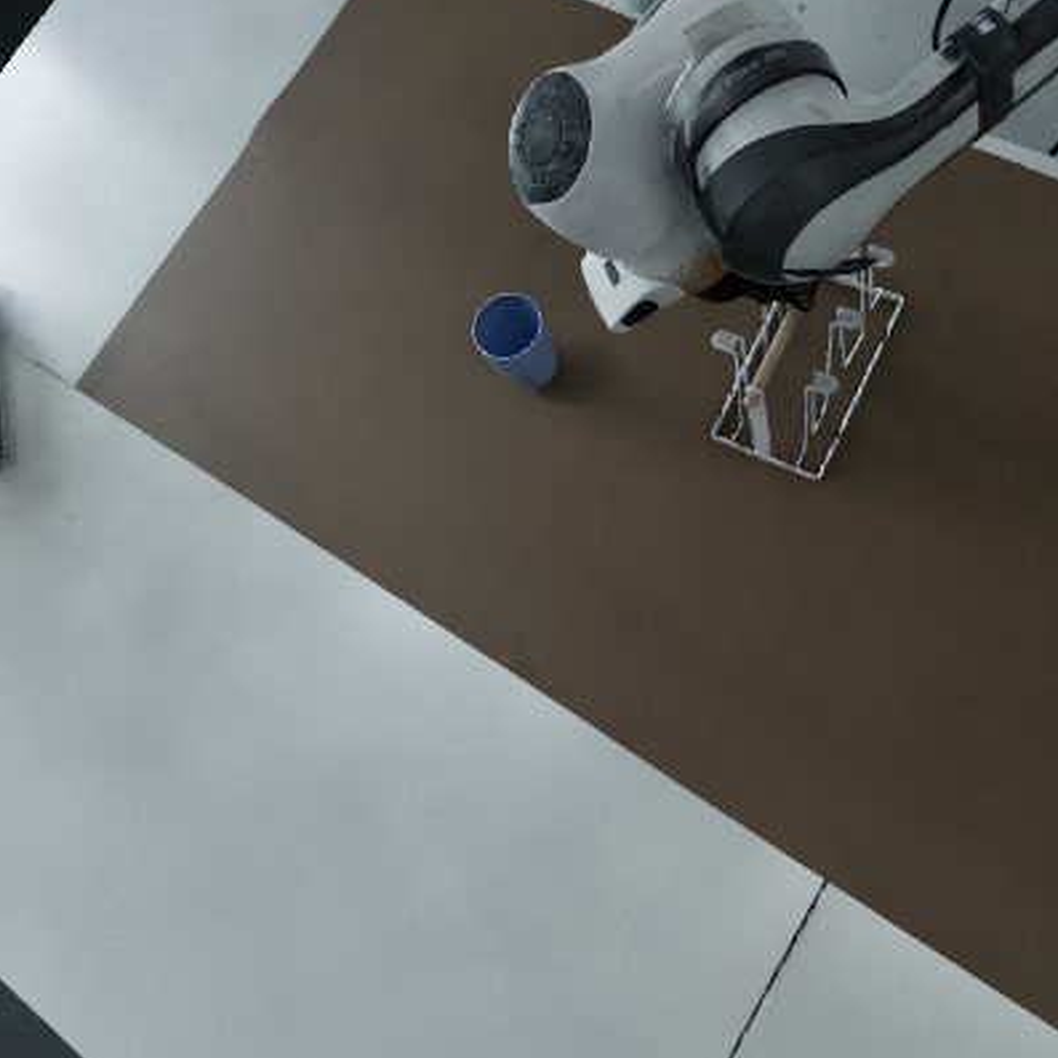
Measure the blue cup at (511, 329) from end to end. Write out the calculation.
Real span ≈ 10.7 cm
Endpoints: (485, 304), (554, 372)
Apparent span = √((554 − 485)² + (372 − 304)²) = 97 px
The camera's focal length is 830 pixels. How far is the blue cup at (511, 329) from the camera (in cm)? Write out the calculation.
Depth = focal length × real span / apparent span = 830 × 10.7 / 97 = 91.6 cm
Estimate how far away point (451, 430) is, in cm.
100.4
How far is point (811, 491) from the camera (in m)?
0.91
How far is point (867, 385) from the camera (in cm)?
92.4
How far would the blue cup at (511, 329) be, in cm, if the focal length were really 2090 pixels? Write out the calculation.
Depth = focal length × real span / apparent span = 2090 × 10.7 / 97 = 230.5 cm
